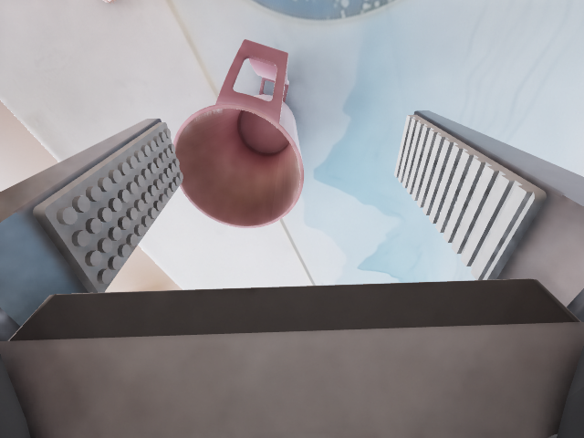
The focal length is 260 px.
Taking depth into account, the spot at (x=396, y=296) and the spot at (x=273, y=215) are 6 in apart.
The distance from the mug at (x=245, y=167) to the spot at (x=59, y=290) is 7 in.
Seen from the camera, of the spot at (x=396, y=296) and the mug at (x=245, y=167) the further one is the mug at (x=245, y=167).
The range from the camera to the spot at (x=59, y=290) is 2 in.
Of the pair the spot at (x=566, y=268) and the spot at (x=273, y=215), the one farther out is the spot at (x=273, y=215).
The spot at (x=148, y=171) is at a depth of 3 in.
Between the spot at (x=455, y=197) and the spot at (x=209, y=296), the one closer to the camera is the spot at (x=209, y=296).
